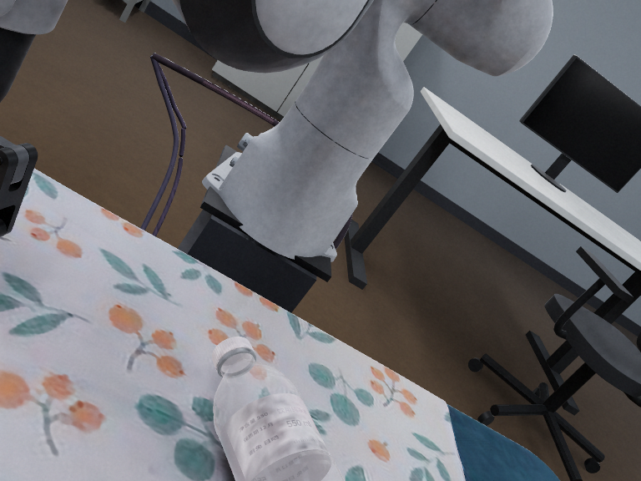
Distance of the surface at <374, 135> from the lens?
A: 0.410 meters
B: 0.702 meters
B: 0.702 meters
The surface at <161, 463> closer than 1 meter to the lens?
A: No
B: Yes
B: Yes
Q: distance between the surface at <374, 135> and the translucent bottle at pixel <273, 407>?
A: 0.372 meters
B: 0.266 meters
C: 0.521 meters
A: 0.372 meters
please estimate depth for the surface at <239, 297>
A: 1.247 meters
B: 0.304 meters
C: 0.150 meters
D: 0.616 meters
D: 0.616 meters
